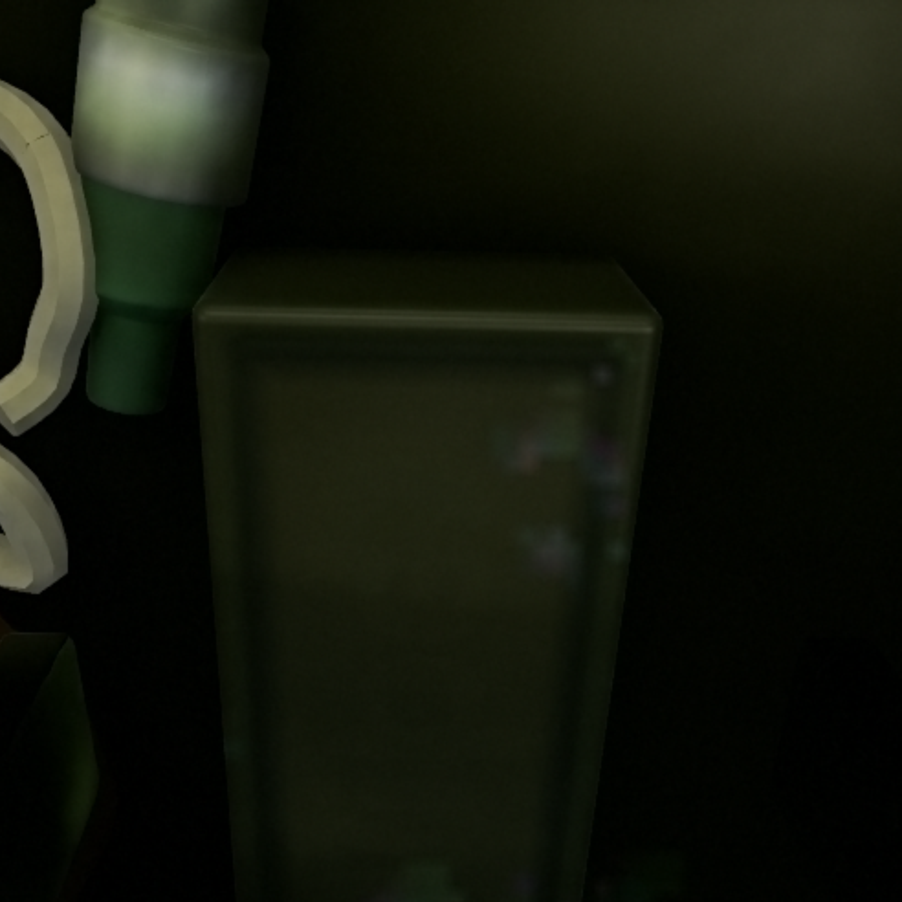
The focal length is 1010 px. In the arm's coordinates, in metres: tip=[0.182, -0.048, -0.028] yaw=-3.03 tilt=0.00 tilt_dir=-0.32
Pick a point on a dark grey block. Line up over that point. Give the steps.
Dark grey block: pixel (497, 404)
Spot straight below the gripper: (432, 621)
Offset right in the image ≈ 0.007 m
Offset up in the image ≈ 0.028 m
Image right, in the arm's axes = (cos(yaw), sin(yaw)) = (cos(-3.03), sin(-3.03)) = (-0.994, -0.111)
Image up, in the arm's axes = (-sin(yaw), cos(yaw)) = (0.111, -0.994)
Move = offset right * image right + offset up * image up = 0.007 * (-0.994, -0.111) + 0.028 * (0.111, -0.994) = (-0.004, -0.029) m
Goal = tip + move = (0.182, -0.048) + (-0.004, -0.029) = (0.178, -0.077) m
Distance to move = sqrt((-0.004)^2 + (-0.029)^2) = 0.029 m
Already lined up (within 0.02 m)? 0.029 >= 0.02, so no
